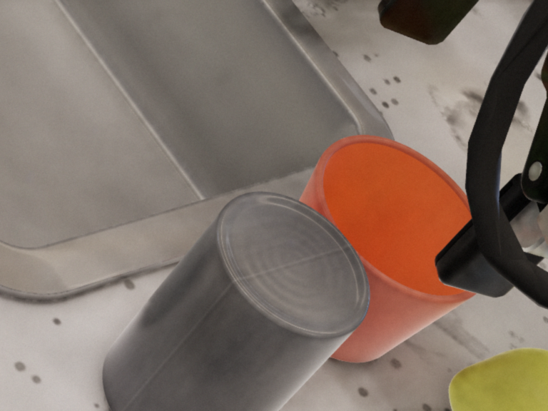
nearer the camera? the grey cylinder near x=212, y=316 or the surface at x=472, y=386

grey cylinder near x=212, y=316

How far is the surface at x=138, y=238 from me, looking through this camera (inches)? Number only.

18.8

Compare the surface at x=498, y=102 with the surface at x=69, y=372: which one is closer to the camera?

surface at x=498, y=102

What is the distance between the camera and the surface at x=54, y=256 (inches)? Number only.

17.9

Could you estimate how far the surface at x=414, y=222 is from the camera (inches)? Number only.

20.0

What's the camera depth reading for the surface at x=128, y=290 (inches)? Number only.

18.4

